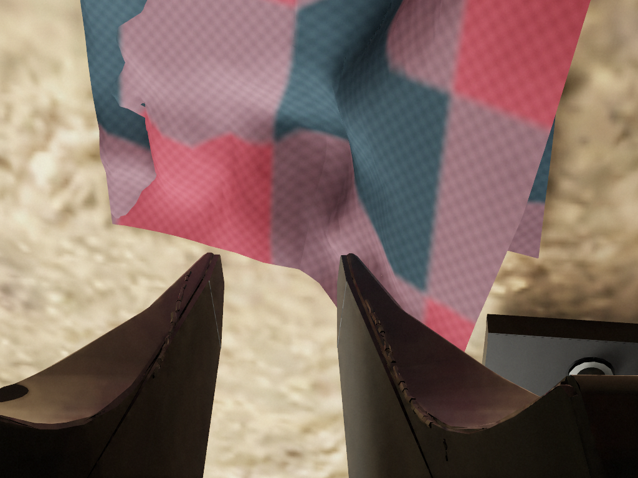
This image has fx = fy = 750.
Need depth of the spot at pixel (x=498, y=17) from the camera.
14.8 cm
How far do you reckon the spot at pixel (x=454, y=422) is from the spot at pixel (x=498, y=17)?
10.6 cm
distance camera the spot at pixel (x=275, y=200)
24.2 cm
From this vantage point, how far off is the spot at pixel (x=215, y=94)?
22.7 cm
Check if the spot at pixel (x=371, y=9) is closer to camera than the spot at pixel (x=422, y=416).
No
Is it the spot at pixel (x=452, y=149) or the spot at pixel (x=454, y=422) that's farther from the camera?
The spot at pixel (x=452, y=149)
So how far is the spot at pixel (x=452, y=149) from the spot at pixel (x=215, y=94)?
8.7 cm
